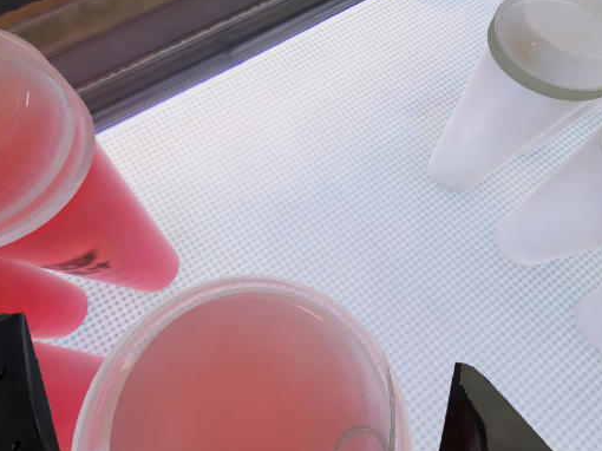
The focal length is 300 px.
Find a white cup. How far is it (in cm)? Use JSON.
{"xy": [555, 23], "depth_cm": 17.7}
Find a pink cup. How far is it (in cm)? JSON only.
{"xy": [208, 430], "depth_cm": 7.4}
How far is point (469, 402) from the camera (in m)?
0.068
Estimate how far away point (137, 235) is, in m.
0.192
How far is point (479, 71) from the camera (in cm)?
21.7
